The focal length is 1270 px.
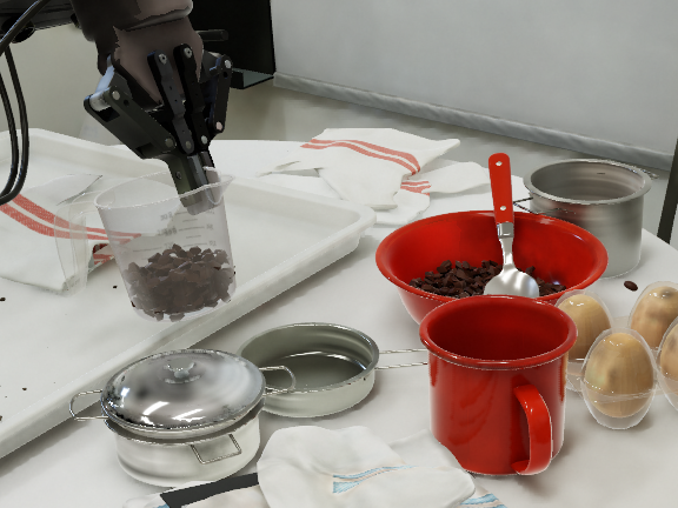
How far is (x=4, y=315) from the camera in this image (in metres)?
0.951

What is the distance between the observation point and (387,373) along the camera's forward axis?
0.858 m

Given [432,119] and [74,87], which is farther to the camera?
[74,87]

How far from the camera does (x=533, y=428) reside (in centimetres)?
69.3

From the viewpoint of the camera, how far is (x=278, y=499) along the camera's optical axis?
616mm

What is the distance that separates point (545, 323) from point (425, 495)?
19.6 centimetres

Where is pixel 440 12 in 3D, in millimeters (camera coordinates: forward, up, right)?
(1852, 353, 149)

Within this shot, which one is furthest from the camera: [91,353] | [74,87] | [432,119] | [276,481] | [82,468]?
[74,87]

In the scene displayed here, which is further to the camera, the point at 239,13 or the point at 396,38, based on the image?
the point at 239,13

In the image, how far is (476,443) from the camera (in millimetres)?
730

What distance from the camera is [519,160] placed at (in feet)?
6.095

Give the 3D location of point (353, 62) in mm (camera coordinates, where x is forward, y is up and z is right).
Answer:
(1997, 301, 23)

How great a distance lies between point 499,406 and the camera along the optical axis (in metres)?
0.716

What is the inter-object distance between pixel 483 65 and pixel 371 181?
2.379ft

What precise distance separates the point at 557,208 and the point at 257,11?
1220 mm

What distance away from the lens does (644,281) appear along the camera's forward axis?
3.189 ft

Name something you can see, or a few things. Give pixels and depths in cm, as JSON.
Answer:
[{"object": "red mug", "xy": [498, 428], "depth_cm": 72.2}, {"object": "pot lid", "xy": [224, 375], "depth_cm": 75.7}, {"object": "clear plastic cup", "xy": [180, 247], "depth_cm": 79.6}, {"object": "steel lidded pot", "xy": [141, 455], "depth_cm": 73.9}, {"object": "white cloth", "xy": [357, 179], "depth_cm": 116.7}, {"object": "spoon", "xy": [530, 287], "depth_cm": 90.7}]

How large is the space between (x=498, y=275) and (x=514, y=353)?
14.1 centimetres
